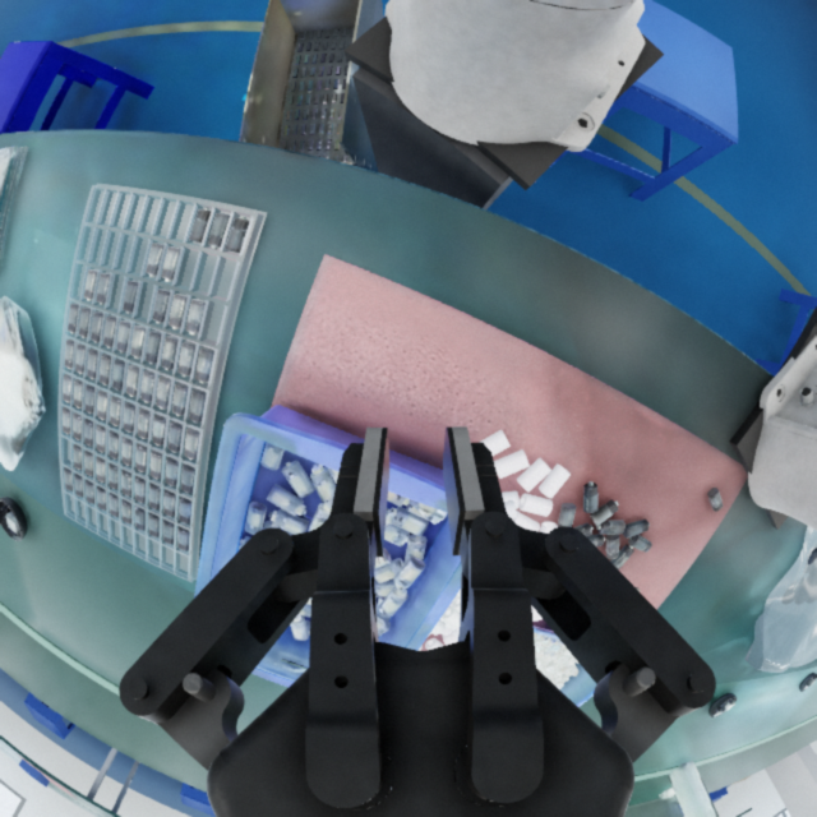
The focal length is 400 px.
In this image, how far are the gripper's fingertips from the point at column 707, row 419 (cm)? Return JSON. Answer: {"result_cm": 30.7}
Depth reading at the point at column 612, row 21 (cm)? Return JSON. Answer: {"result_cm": 10.1}
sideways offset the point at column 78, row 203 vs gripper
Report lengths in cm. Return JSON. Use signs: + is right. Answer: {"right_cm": -29.7}
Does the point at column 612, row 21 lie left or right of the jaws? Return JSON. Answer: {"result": "right"}
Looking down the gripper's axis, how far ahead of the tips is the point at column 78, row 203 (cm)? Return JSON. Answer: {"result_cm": 20.5}
